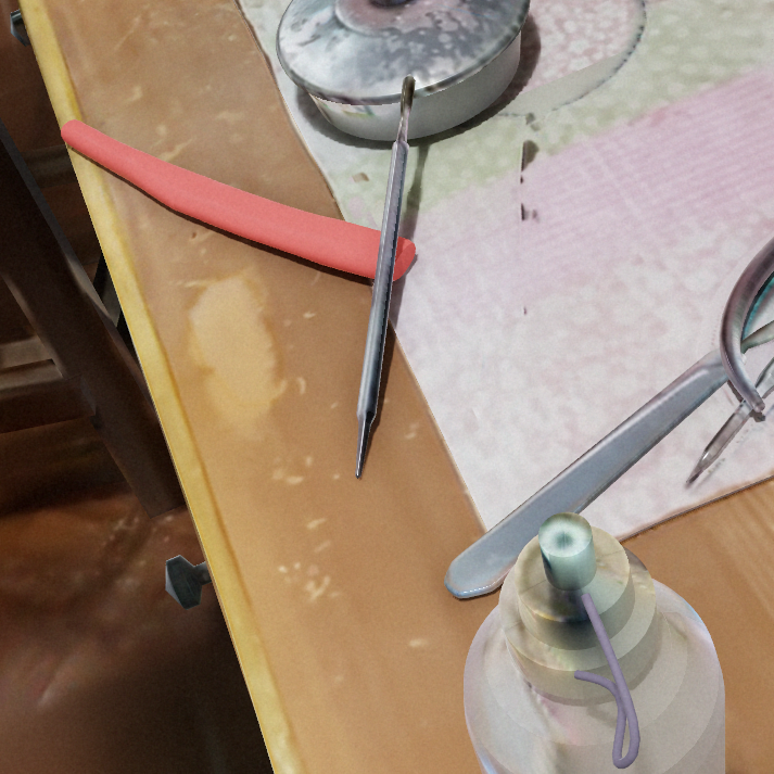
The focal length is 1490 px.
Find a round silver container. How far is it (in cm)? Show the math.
Location: (351, 22)
Endpoints: (275, 40), (519, 40)
Span in the image = 519 - 275 = 244 px
True span ≈ 8.7 cm
Distance from the camera = focal length · true span / span in the image = 1490 · 8.7 / 244 = 53.1 cm
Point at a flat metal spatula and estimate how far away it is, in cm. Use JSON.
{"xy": [624, 442], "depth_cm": 41.1}
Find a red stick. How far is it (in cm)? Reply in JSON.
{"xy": [358, 250], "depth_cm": 47.7}
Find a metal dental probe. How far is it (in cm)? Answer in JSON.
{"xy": [364, 413], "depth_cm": 43.7}
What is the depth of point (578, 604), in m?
0.255
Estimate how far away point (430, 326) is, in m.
0.461
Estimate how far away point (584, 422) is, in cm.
42.2
